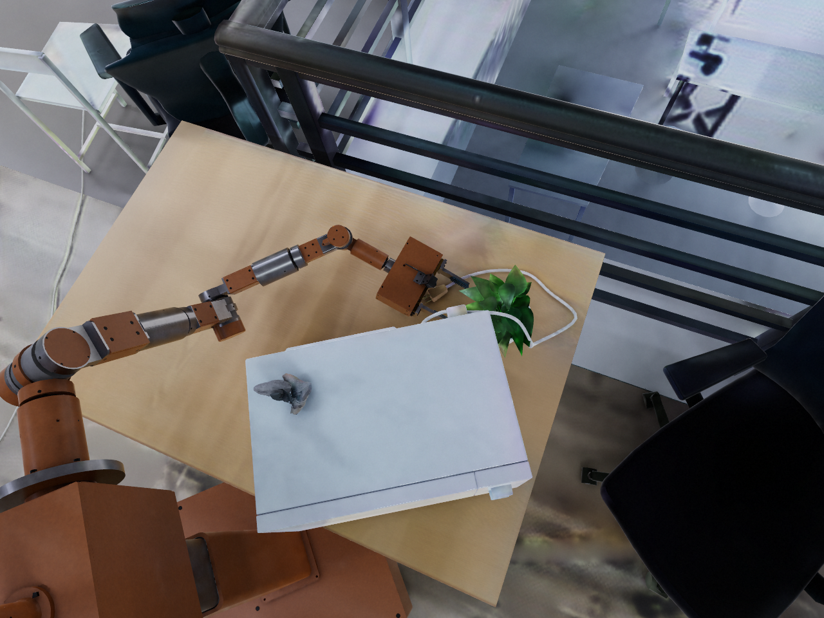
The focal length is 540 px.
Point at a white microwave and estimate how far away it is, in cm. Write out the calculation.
Pixel: (398, 393)
Edges: (251, 438), (511, 396)
Apparent span = sqrt((511 - 251)**2 + (438 - 396)**2) = 263 px
Real span ~ 46.0 cm
Distance = focal length * real span / apparent span = 540 * 46.0 / 263 = 94.4 cm
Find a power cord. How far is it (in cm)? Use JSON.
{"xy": [534, 343], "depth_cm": 116.2}
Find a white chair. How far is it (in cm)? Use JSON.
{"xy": [51, 74], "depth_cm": 185.1}
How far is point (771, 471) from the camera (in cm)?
138.0
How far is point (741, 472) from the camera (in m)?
1.385
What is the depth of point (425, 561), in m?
1.102
